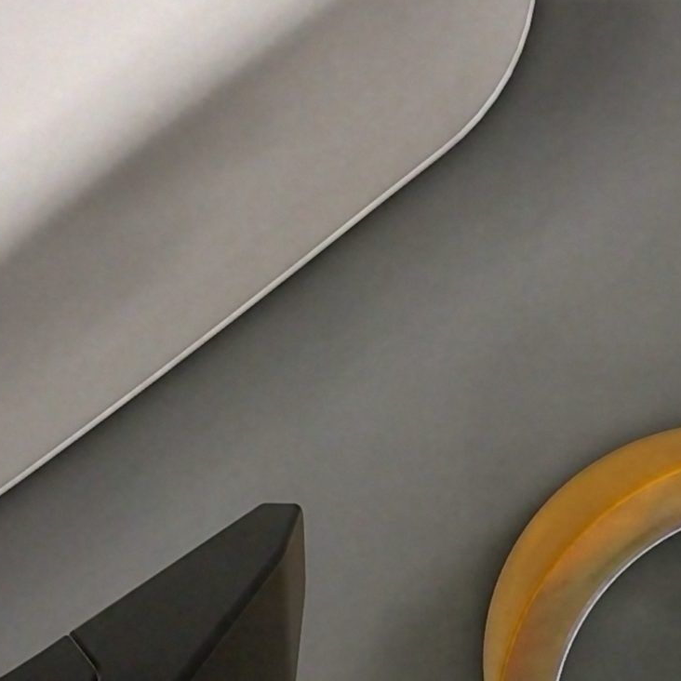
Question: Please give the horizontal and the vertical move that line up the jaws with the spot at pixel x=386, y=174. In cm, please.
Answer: Roughly 1.6 cm left and 1.8 cm up.

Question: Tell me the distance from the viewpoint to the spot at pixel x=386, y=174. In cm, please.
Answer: Looks like 20.0 cm.

